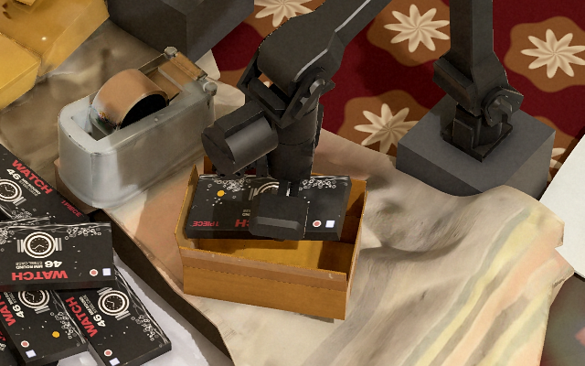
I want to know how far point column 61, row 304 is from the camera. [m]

2.56 m

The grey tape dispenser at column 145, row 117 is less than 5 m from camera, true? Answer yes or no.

yes

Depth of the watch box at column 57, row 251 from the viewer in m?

2.55 m

